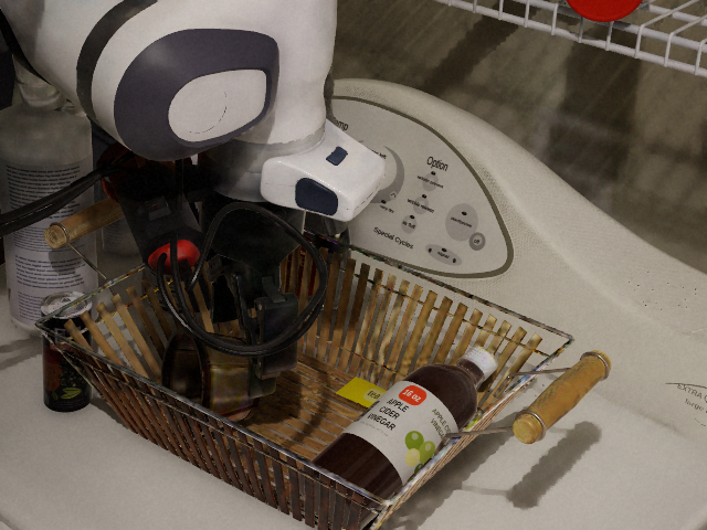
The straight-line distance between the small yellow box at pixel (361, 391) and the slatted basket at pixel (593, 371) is 24.9cm.
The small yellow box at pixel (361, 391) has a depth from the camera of 110.2cm.
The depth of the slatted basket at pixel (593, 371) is 91.0cm.
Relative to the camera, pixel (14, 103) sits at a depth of 225.8cm.
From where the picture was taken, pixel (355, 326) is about 113.3cm away.
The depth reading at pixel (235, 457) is 95.4cm.
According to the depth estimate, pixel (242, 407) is 102.8cm from the camera.
